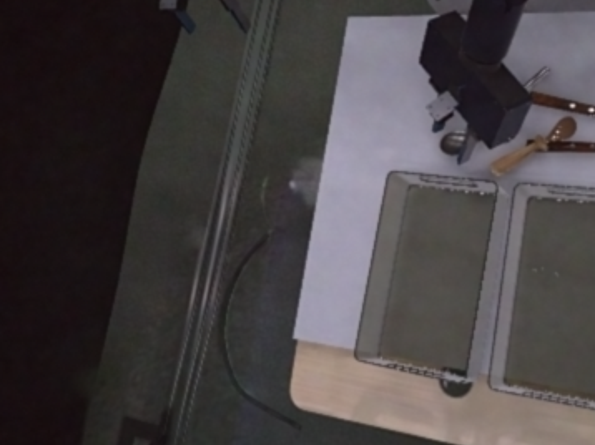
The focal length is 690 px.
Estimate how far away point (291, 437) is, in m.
1.67
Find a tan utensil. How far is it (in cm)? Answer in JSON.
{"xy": [560, 132], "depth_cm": 91.3}
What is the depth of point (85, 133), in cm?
181.8
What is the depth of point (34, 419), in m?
1.73
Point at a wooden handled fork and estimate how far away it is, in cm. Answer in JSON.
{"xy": [574, 146], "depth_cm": 91.0}
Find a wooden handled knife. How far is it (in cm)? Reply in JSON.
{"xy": [589, 112], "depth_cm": 91.0}
